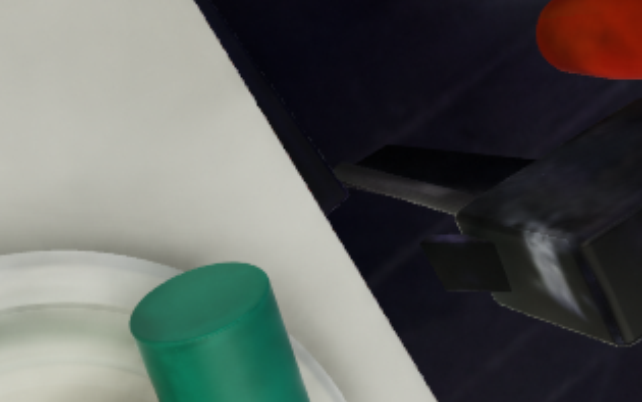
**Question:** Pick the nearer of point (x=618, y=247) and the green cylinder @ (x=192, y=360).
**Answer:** Point (x=618, y=247)

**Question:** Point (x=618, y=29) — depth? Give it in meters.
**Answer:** 0.263m

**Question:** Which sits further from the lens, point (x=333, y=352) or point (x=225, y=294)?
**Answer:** Point (x=333, y=352)

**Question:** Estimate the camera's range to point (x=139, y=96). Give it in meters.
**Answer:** 0.236m

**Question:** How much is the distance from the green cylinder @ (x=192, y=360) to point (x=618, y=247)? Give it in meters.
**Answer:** 0.082m

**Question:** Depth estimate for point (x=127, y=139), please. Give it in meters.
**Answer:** 0.236m

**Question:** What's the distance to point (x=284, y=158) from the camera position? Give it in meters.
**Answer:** 0.250m

